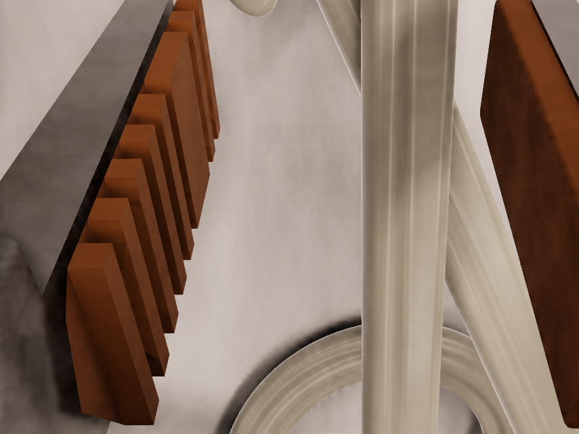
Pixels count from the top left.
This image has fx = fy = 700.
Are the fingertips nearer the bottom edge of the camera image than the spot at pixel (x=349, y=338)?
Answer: No.
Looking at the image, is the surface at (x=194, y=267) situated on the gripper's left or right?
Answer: Left.
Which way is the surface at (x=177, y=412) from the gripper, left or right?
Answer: Left.
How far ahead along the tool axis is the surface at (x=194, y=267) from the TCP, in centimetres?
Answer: Approximately 2.2 cm.
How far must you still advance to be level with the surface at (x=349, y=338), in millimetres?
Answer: Approximately 17 mm.
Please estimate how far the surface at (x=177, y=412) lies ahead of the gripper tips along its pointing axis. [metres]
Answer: Approximately 0.012 m.
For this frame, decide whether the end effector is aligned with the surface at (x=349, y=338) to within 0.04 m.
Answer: No.
